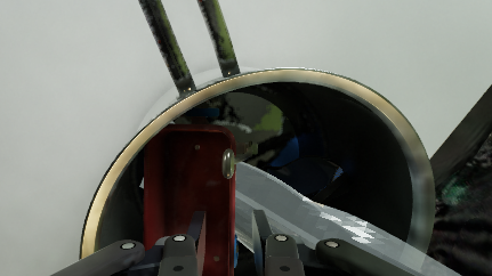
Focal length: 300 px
> Would the gripper have to move left or right to meet point (104, 92)?
1: right
2: left
2
> What left-right shift would put the TCP in line with point (83, 54)?
1: left by 3.9 inches
2: right by 3.9 inches
1
> Determine how far the end effector tips are from point (169, 202).
1: 1.7 inches
2: 0.8 inches
3: 0.4 inches
1
> how far ahead of the gripper tips is point (83, 54) along its axis
1: 0.9 inches
2: 1.5 inches
2
> For the hand to aim right at point (83, 54), up or down according to its camera?
1: up
2: down
1
> What vertical jog, in the end effector's frame, puts the fingertips in line with point (104, 92)?
1: down by 3.0 inches
2: up by 3.0 inches
2
